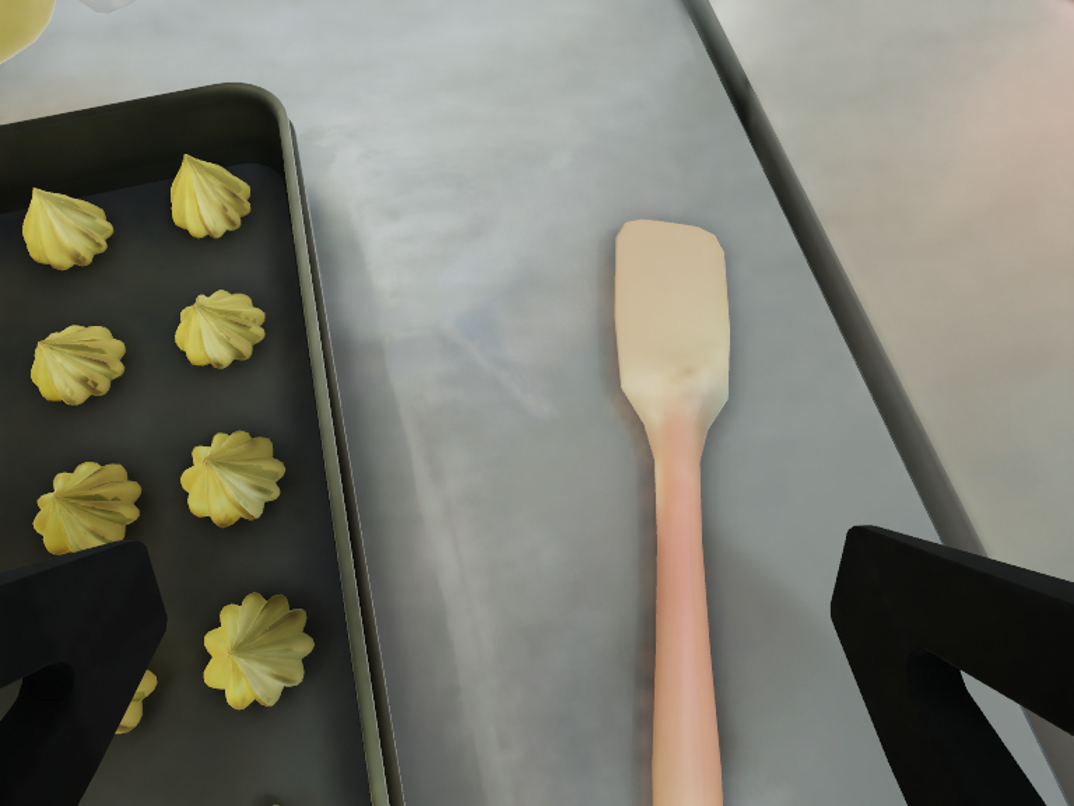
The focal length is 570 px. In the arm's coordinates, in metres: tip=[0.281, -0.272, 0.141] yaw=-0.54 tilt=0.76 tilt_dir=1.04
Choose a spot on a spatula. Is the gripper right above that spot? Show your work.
Spatula: pixel (691, 280)
Spot straight below the gripper: (523, 611)
Offset right in the picture ~ 0.071 m
Offset up in the picture ~ 0.134 m
Picture right, in the arm's axes = (cos(yaw), sin(yaw)) = (cos(-0.54), sin(-0.54)) = (0.858, -0.514)
Picture up, in the arm's axes = (-sin(yaw), cos(yaw)) = (0.514, 0.858)
Move = offset right * picture right + offset up * picture up = 0.071 * (0.858, -0.514) + 0.134 * (0.514, 0.858) = (0.130, 0.078) m
New position = tip + move = (0.281, -0.272) + (0.130, 0.078) = (0.411, -0.194) m
Distance to move = sqrt(0.130**2 + 0.078**2) = 0.152 m
Lined up (within 0.02 m)? 0.152 >= 0.02, so no
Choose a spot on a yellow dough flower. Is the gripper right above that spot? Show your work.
Yellow dough flower: pixel (210, 191)
Spot straight below the gripper: (523, 611)
Offset right in the picture ~ -0.133 m
Offset up in the picture ~ 0.165 m
Picture right, in the arm's axes = (cos(yaw), sin(yaw)) = (cos(-0.54), sin(-0.54)) = (0.858, -0.514)
Picture up, in the arm's axes = (-sin(yaw), cos(yaw)) = (0.514, 0.858)
Move = offset right * picture right + offset up * picture up = -0.133 * (0.858, -0.514) + 0.165 * (0.514, 0.858) = (-0.029, 0.210) m
New position = tip + move = (0.281, -0.272) + (-0.029, 0.210) = (0.252, -0.062) m
Distance to move = sqrt((-0.029)**2 + 0.210**2) = 0.212 m
Lined up (within 0.02 m)? 0.212 >= 0.02, so no
